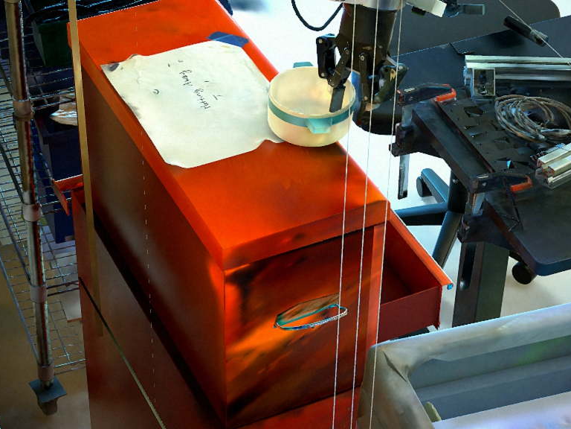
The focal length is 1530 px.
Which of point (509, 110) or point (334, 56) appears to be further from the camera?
point (509, 110)

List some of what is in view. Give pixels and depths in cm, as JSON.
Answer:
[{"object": "coiled cable", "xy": [529, 102], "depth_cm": 262.1}]

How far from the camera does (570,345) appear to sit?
2203mm

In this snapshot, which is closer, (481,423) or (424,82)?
(481,423)

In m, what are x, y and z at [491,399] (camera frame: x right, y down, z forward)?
(0.297, 0.266, 2.196)

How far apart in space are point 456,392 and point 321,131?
41.7 cm

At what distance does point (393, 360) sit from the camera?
6.693 ft

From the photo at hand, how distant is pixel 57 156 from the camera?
276.2cm

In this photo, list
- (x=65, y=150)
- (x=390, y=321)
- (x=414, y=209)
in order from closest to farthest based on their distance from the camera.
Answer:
(x=390, y=321), (x=65, y=150), (x=414, y=209)

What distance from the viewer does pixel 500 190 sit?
2.481m

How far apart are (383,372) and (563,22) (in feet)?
3.601

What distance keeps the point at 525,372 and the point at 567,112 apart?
592mm

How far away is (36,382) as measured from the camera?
10.028 ft

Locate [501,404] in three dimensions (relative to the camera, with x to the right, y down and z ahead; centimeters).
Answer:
(31.2, 27.5, 220.7)

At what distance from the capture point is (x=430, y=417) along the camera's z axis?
2.050 meters

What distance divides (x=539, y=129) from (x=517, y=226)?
216 millimetres

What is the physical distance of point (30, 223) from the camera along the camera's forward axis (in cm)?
275.9

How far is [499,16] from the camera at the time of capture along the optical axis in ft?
10.564
